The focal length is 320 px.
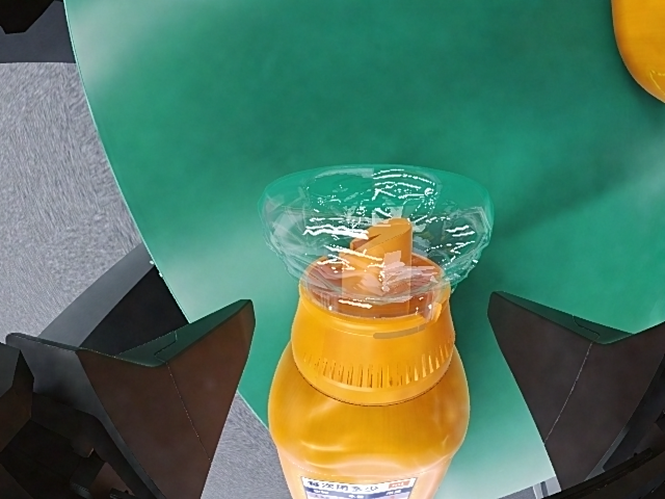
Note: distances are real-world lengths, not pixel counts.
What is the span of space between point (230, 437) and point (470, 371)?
1.710 metres

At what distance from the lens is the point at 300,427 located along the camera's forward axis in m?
0.088

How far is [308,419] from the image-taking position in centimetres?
8.7

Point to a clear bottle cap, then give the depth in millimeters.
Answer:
(348, 211), 60 millimeters

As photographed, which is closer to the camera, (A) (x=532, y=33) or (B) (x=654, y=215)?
(A) (x=532, y=33)

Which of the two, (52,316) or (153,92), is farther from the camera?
(52,316)

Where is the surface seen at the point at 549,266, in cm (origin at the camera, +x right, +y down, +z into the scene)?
(10.8, 0.9, 13.2)

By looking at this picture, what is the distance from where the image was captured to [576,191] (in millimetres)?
115

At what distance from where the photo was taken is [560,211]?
0.392 ft

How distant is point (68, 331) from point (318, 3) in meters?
0.355

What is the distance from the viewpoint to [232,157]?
0.377 feet

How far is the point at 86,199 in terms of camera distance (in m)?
0.887

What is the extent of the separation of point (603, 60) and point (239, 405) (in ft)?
5.126

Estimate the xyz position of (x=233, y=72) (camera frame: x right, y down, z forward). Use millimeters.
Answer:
(-37, -66, 101)

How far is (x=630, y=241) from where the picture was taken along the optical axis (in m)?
0.124

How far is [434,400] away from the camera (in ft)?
0.279

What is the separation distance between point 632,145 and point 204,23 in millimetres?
204
